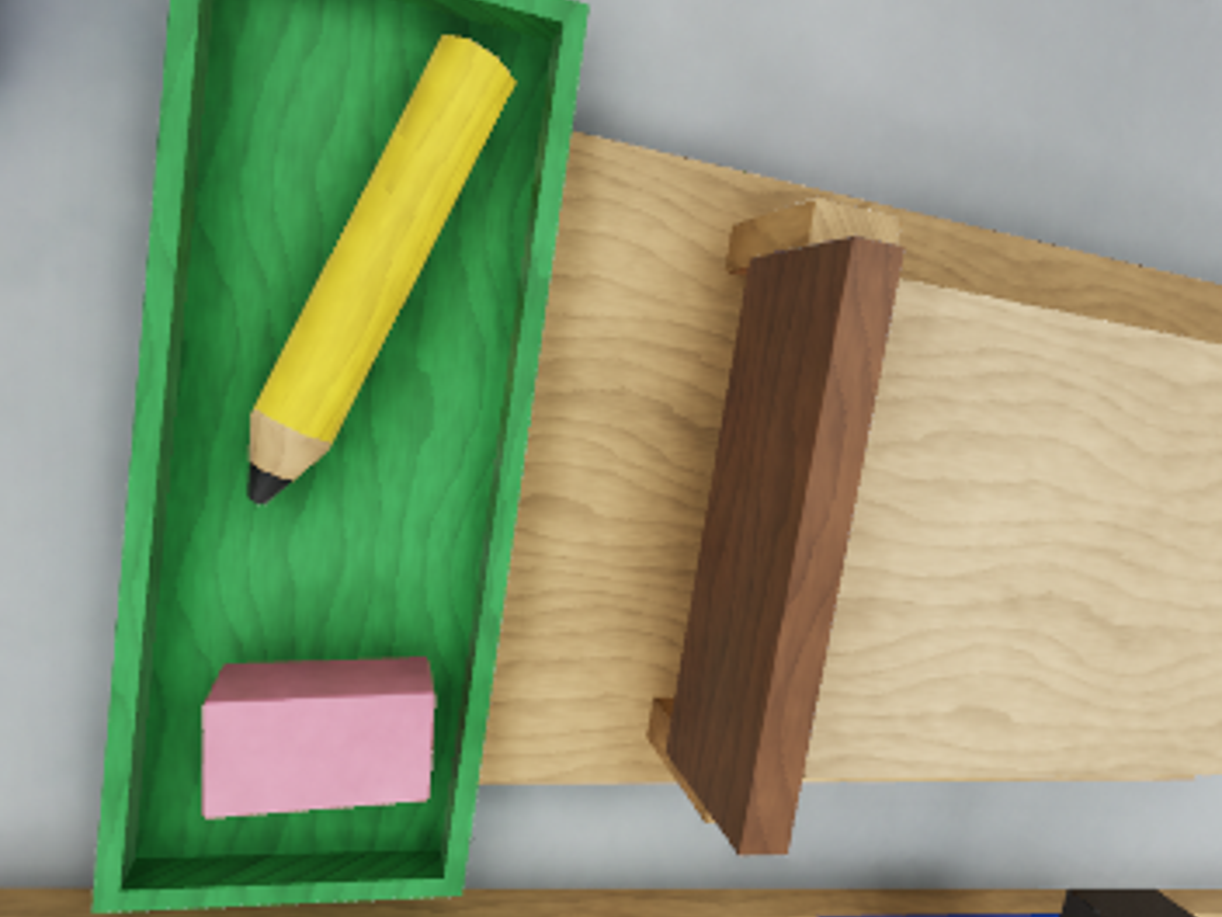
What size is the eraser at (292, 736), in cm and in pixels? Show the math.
Actual span ≈ 3.6 cm
Edges: (201, 740), (433, 732)
Span in pixels = √((433 − 201)² + (740 − 732)²) = 232 px
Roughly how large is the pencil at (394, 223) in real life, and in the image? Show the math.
Actual span ≈ 8.0 cm
Edges: (253, 503), (484, 48)
Span in pixels = √((484 − 253)² + (503 − 48)²) = 510 px
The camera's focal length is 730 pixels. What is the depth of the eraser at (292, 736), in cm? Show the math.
Distance from the camera = focal length × actual span / span in pixels = 730 × 3.6 / 232 = 11.3 cm
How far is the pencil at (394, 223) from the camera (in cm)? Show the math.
Distance from the camera = focal length × actual span / span in pixels = 730 × 8.0 / 510 = 11.5 cm
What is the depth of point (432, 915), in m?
0.144
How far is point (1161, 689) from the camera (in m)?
0.141
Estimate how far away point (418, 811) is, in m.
0.141
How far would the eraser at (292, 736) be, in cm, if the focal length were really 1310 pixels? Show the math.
Distance from the camera = focal length × actual span / span in pixels = 1310 × 3.6 / 232 = 20.3 cm
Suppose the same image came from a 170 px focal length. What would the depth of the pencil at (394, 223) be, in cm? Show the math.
Distance from the camera = focal length × actual span / span in pixels = 170 × 8.0 / 510 = 2.7 cm
